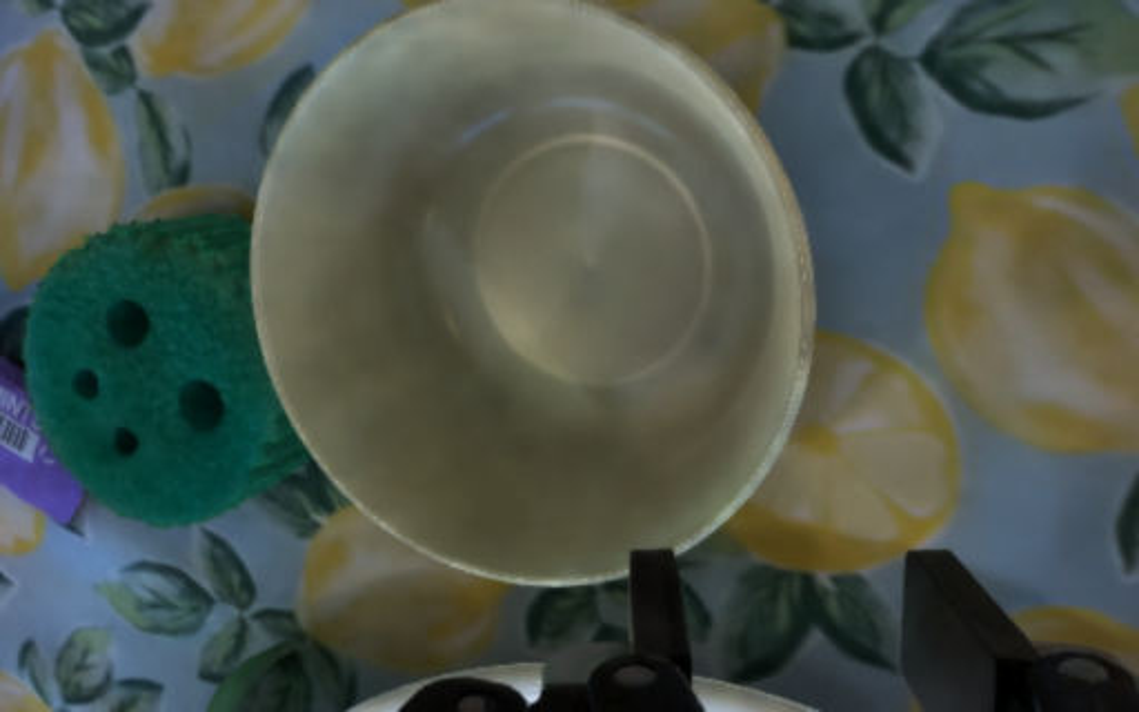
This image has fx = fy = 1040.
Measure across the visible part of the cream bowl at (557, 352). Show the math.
Physical size ≈ 14.5 cm
Edge pixels: (251, 293), (813, 293)
Apparent size = 813 − 251 = 562 px
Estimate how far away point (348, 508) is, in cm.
36.1
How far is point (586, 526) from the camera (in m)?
0.280
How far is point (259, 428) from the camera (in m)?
0.317
